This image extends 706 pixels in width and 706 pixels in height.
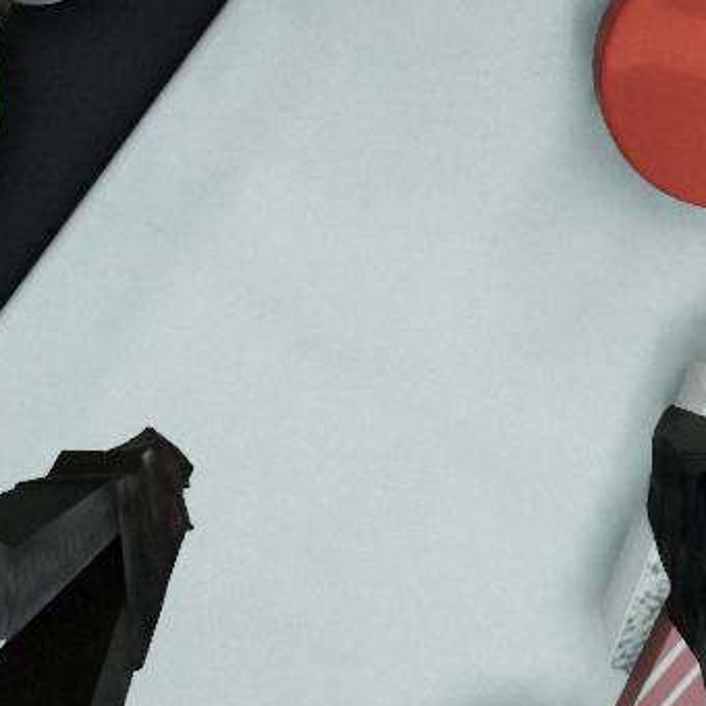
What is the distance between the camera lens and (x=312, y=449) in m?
0.31

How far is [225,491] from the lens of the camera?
31.4 centimetres

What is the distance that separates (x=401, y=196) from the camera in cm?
28.8

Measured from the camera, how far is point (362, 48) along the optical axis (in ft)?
0.91

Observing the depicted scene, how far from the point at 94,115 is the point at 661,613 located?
0.15 metres

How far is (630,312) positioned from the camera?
0.29m

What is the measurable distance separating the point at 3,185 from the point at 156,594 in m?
0.14

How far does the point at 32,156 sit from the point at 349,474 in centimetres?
9.2

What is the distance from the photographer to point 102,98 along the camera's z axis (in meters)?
0.29

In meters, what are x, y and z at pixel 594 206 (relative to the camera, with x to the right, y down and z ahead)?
(0.048, -0.029, 0.286)

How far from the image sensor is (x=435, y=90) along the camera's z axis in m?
0.28

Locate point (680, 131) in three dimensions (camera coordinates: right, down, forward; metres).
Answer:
(0.060, -0.040, 0.261)

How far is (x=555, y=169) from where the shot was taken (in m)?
0.28

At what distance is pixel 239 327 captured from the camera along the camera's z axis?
0.985 feet

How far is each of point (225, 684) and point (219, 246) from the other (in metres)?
0.10

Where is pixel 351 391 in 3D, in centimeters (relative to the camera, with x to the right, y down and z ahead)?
(0.0, 0.8, 30.3)

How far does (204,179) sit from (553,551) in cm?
10.9

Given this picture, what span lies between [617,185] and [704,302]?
0.03m
